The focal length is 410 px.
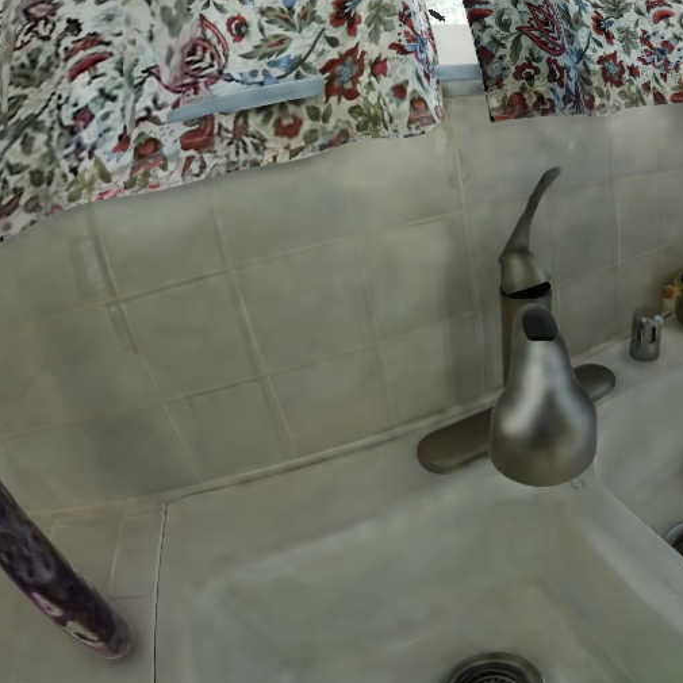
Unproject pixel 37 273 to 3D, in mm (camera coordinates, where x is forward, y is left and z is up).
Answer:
(309, 288, 48)

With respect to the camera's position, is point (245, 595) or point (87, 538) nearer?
point (245, 595)

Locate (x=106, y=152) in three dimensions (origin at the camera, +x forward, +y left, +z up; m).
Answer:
(0.258, 0.189, 0.135)

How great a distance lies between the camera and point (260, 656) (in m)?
0.358

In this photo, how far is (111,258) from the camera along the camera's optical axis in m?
0.320

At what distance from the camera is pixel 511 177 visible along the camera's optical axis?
36.0cm

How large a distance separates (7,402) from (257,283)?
325 millimetres

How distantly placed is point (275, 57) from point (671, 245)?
57.9 centimetres

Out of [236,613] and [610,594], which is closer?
[610,594]

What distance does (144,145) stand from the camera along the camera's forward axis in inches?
10.38

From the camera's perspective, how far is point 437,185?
1.148ft

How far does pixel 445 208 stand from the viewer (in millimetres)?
361

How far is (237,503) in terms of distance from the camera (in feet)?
1.321

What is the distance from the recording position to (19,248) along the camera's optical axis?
29.6cm

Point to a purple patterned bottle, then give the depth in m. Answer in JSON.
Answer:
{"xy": [115, 634], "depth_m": 0.230}

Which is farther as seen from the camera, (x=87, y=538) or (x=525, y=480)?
(x=87, y=538)

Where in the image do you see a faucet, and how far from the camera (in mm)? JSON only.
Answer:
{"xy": [529, 417], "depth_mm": 152}

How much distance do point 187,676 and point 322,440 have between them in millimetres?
280

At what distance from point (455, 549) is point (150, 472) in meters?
0.337
